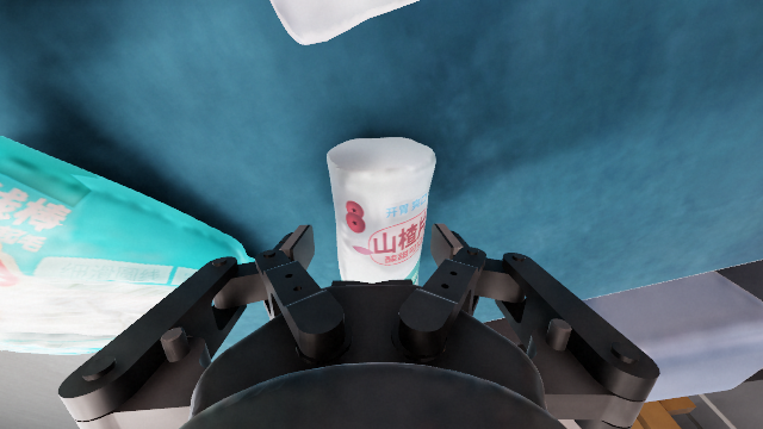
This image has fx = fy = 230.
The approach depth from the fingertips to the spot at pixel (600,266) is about 5 centimeters.
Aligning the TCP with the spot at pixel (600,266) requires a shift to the right.
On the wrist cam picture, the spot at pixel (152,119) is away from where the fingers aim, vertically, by 7 centimeters up.
